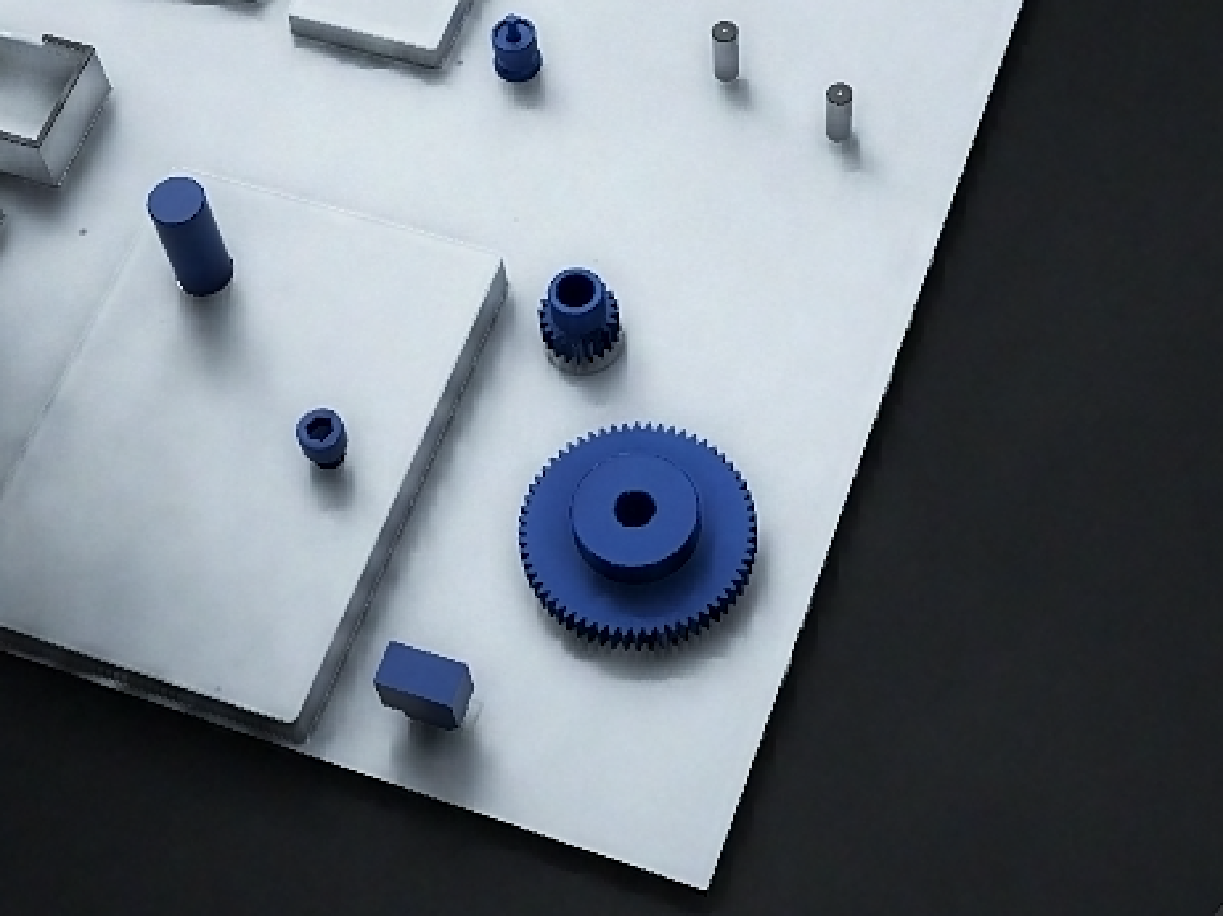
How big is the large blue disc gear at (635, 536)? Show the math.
Actual size ≈ 6.3 cm
Opposite edges: (519, 536), (757, 536)
Apparent size = 757 - 519 = 238 px
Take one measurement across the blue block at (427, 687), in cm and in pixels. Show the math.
Actual size ≈ 2.5 cm
Opposite edges: (376, 671), (468, 700)
Apparent size = √((468 - 376)² + (700 - 671)²) = 96 px
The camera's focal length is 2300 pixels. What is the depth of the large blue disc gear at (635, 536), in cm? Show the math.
Depth = focal length · actual size / apparent size = 2300 · 6.3 / 238 = 60.9 cm
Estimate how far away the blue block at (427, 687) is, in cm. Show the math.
Depth = focal length · actual size / apparent size = 2300 · 2.5 / 96 = 59.9 cm
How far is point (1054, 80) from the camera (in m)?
0.68
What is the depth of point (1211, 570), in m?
0.60
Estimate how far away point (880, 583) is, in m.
0.61
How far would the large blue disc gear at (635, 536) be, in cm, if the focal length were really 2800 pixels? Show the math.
Depth = focal length · actual size / apparent size = 2800 · 6.3 / 238 = 74.1 cm
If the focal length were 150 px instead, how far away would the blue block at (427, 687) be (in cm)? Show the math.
Depth = focal length · actual size / apparent size = 150 · 2.5 / 96 = 3.9 cm
